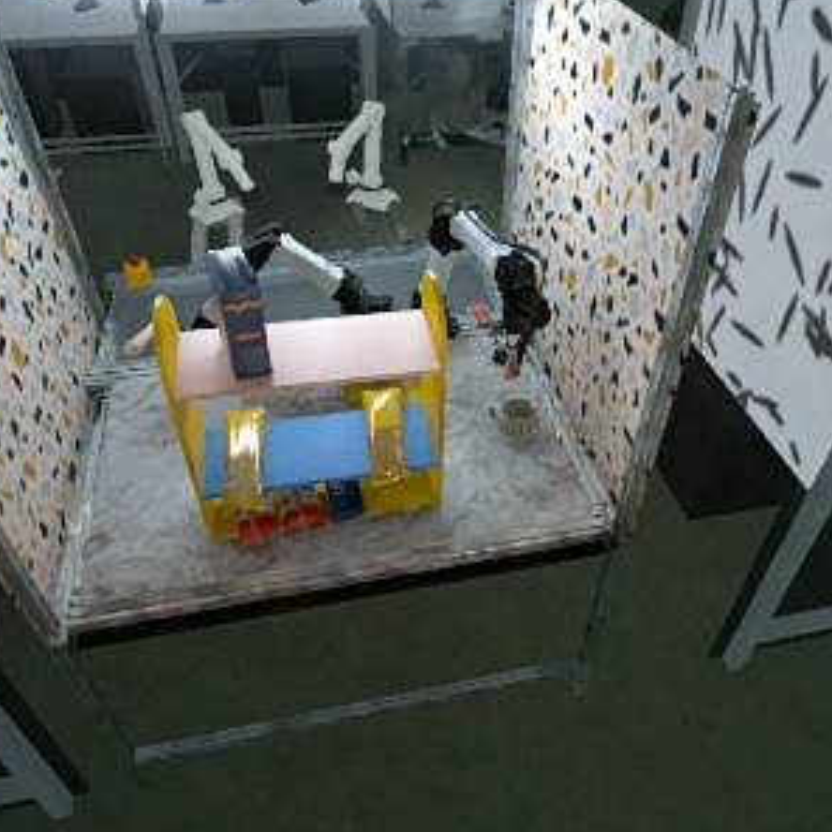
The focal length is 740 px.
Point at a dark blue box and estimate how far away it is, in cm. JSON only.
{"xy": [237, 279], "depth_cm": 126.4}
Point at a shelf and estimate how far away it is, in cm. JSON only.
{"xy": [408, 347], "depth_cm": 145.5}
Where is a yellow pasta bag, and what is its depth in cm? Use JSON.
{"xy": [248, 439], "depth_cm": 158.2}
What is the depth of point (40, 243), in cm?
182.9
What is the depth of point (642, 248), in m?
1.463
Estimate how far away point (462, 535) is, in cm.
162.1
